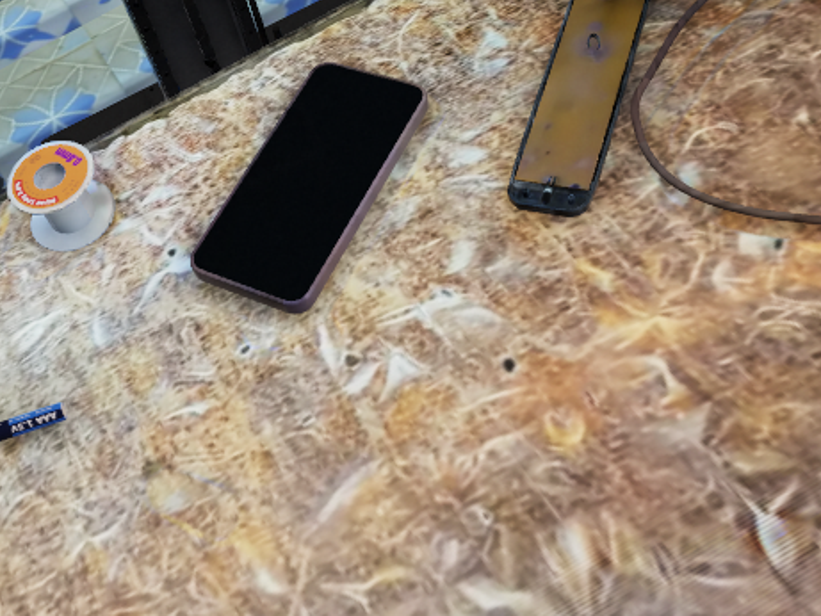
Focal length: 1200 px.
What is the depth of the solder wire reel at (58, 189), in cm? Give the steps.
Real size: about 6.6 cm
Edge pixels: (31, 149), (93, 241)
Size in pixels = sqrt((93 - 31)^2 + (241 - 149)^2) = 111 px
Distance = focal length * real size / size in pixels = 1200 * 6.6 / 111 = 71.4 cm
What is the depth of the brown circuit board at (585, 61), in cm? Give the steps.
Real size: about 4.0 cm
Edge pixels: (557, 52), (623, 73)
Size in pixels = sqrt((623 - 557)^2 + (73 - 52)^2) = 69 px
Distance = focal length * real size / size in pixels = 1200 * 4.0 / 69 = 69.6 cm
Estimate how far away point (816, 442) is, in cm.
53.8
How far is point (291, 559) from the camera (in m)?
0.569
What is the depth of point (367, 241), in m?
0.664
